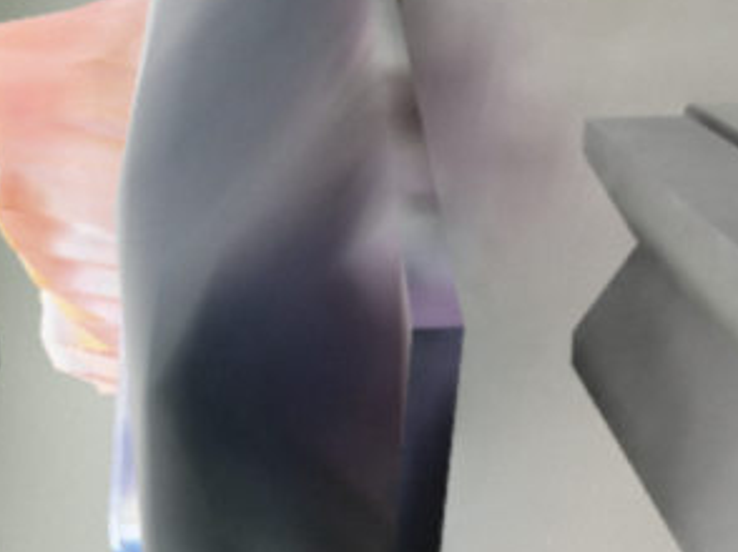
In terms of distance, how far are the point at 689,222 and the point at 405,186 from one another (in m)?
0.02

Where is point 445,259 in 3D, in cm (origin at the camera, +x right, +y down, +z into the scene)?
(0.4, -0.1, 8.9)

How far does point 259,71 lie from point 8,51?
32.9 centimetres

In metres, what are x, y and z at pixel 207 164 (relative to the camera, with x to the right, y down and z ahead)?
(-0.014, -0.009, 0.127)

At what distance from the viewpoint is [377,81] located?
0.11 m

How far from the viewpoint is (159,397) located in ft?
0.38

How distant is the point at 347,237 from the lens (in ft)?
0.32

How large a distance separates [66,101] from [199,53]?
303 mm

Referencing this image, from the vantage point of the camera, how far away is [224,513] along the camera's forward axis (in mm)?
108

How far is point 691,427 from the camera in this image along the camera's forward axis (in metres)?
0.09

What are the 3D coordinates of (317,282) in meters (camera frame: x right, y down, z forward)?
(-0.003, 0.000, 0.097)

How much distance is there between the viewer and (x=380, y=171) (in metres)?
0.10

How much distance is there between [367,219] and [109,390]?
563mm

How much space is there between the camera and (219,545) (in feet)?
0.36

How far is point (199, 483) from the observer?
0.11m

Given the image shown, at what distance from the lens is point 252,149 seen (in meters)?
0.12

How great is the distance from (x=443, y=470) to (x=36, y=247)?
394 millimetres
